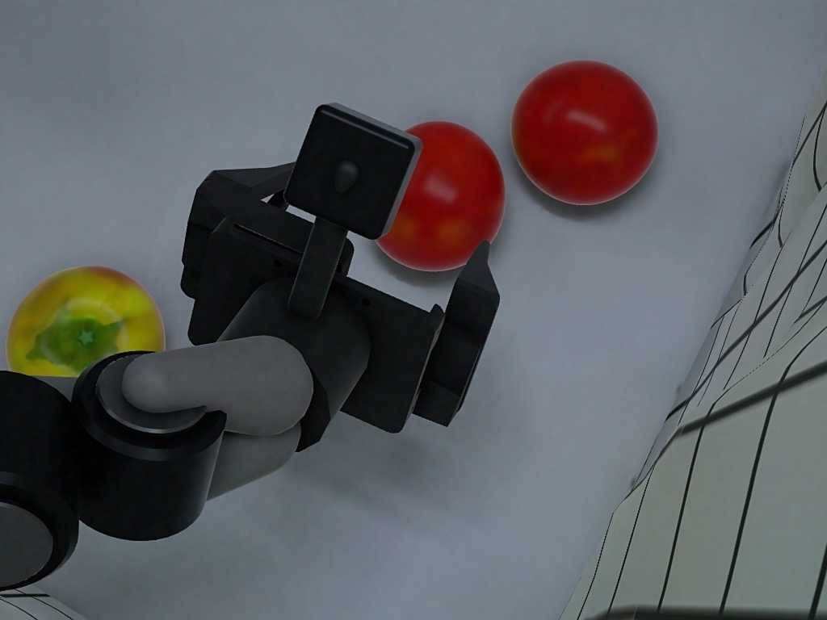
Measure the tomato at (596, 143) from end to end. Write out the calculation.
Physical size ≈ 7.3 cm
Opposite edges: (532, 79), (636, 183)
Size in the image = √((636 - 532)² + (183 - 79)²) = 147 px
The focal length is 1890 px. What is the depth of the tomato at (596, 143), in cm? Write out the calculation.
Distance from the camera = focal length × physical size / size in the image = 1890 × 7.3 / 147 = 93.9 cm
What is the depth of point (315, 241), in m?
0.74
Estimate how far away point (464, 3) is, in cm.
98.0
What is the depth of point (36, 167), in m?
0.97
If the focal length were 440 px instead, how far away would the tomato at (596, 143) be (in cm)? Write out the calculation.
Distance from the camera = focal length × physical size / size in the image = 440 × 7.3 / 147 = 21.9 cm
